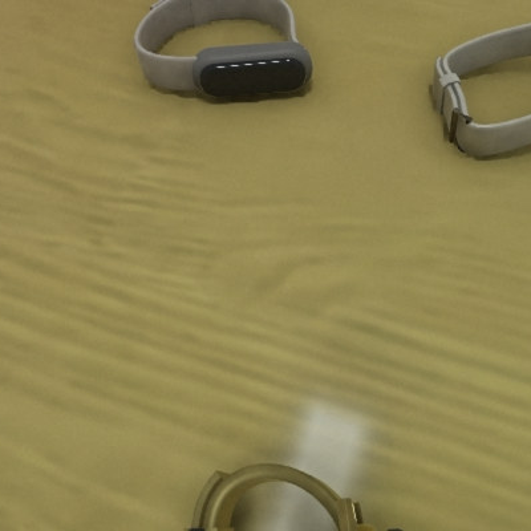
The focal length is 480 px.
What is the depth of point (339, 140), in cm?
19.5
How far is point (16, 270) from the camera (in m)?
0.166
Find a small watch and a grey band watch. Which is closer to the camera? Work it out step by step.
Small watch: at (228, 491), depth ≈ 9.7 cm
Grey band watch: at (288, 71), depth ≈ 19.5 cm
Comparison: 9.7 < 19.5
Answer: small watch
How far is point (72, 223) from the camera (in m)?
0.175
